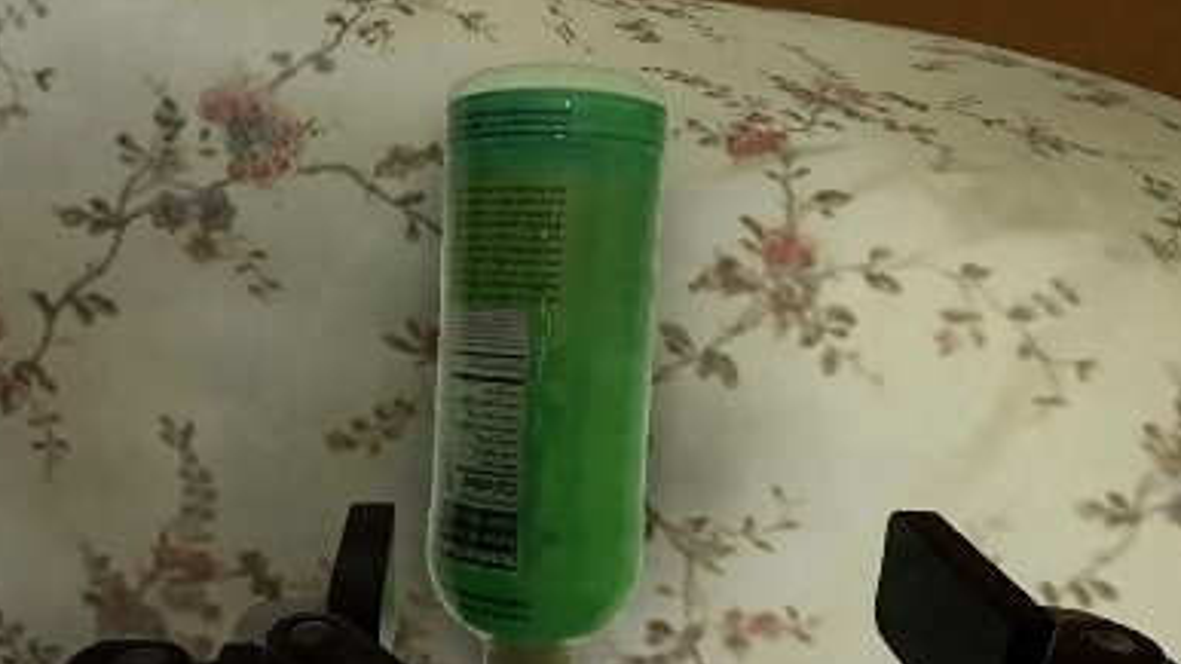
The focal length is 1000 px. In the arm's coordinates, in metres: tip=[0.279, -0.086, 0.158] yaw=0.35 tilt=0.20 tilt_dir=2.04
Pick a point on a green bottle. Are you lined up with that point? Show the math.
Green bottle: pixel (543, 537)
Where the gripper would land: (571, 437)
Gap right in the image ~ -0.007 m
Gap up in the image ~ -0.028 m
Image right, in the arm's axes = (cos(yaw), sin(yaw)) = (cos(0.35), sin(0.35)) = (0.939, 0.343)
Image up, in the arm's axes = (-sin(yaw), cos(yaw)) = (-0.343, 0.939)
Move = gap right * image right + gap up * image up = -0.007 * (0.939, 0.343) + (-0.028) * (-0.343, 0.939) = (0.003, -0.029) m
New position = tip + move = (0.279, -0.086) + (0.003, -0.029) = (0.282, -0.115) m
Distance to move = sqrt(0.003**2 + (-0.029)**2) = 0.029 m
Lined up (within 0.02 m)? 0.029 >= 0.02, so no
